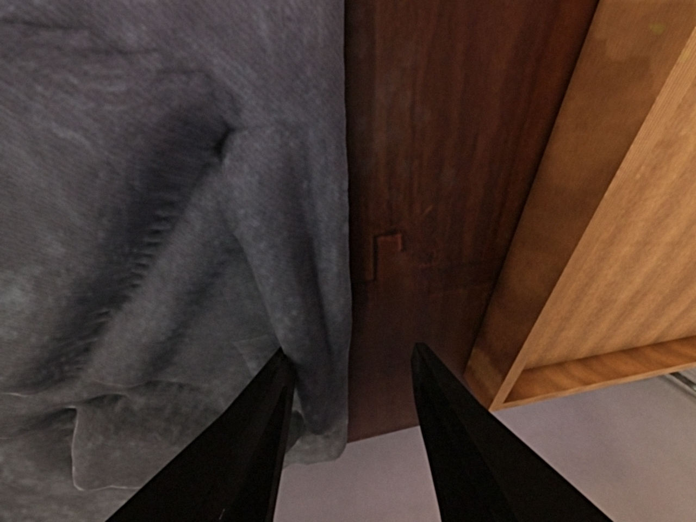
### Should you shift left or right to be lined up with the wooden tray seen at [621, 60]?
right

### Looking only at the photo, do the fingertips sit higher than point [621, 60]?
no

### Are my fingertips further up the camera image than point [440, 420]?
yes

